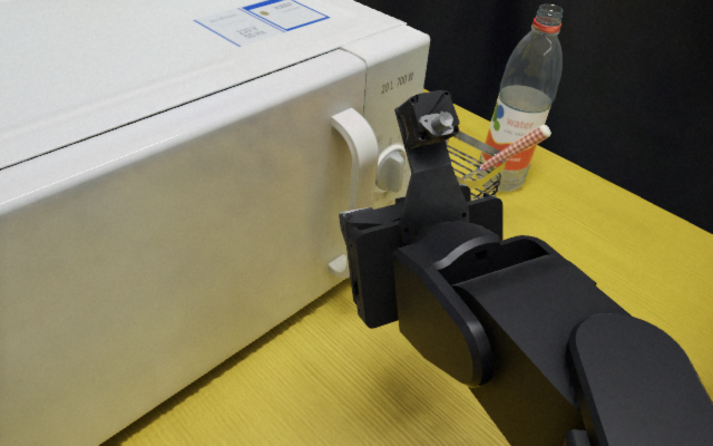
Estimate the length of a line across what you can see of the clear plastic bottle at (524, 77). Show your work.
Physical size: about 6.1 cm
Endpoints: (504, 72), (557, 86)
Size in the image = sqrt((557 - 504)^2 + (86 - 72)^2) = 55 px
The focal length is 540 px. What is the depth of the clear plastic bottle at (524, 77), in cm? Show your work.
Distance from the camera = focal length * physical size / size in the image = 540 * 6.1 / 55 = 59.9 cm
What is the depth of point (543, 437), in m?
0.218
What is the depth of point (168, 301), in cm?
38.3
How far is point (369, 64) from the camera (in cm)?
40.6
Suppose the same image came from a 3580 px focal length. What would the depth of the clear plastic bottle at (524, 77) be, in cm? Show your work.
Distance from the camera = focal length * physical size / size in the image = 3580 * 6.1 / 55 = 397.1 cm
